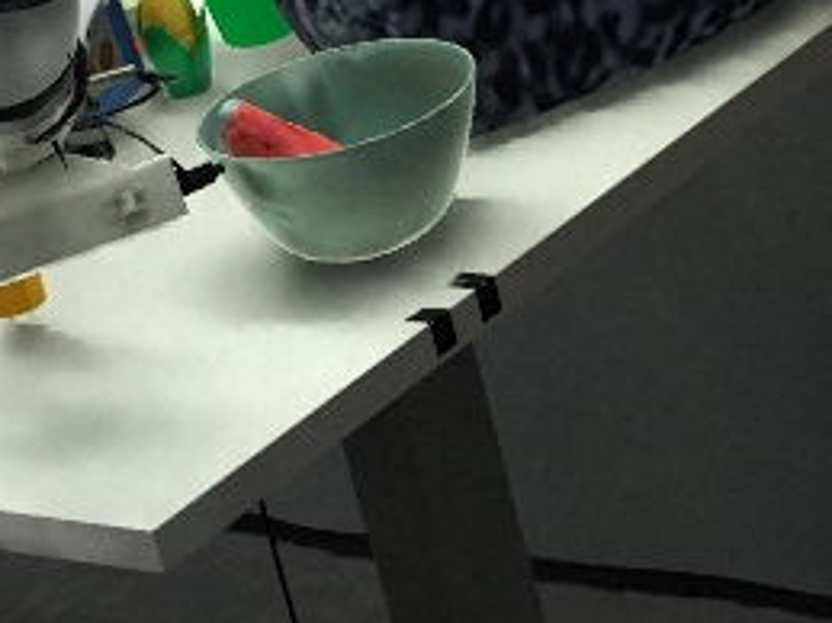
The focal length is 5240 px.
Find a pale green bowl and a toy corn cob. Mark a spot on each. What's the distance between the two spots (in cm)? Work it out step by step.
Pale green bowl: pixel (393, 123), depth ≈ 309.4 cm
Toy corn cob: pixel (178, 49), depth ≈ 333.3 cm
Difference across the image ≈ 13.5 cm
Depth difference = 333.3 - 309.4 = 23.9 cm
Distance = √(difference across the image² + depth difference²) = √(13.5² + 23.9²) = 27.4 cm
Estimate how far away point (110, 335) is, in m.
3.036
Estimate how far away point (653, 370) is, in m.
4.156
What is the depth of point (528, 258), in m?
2.982
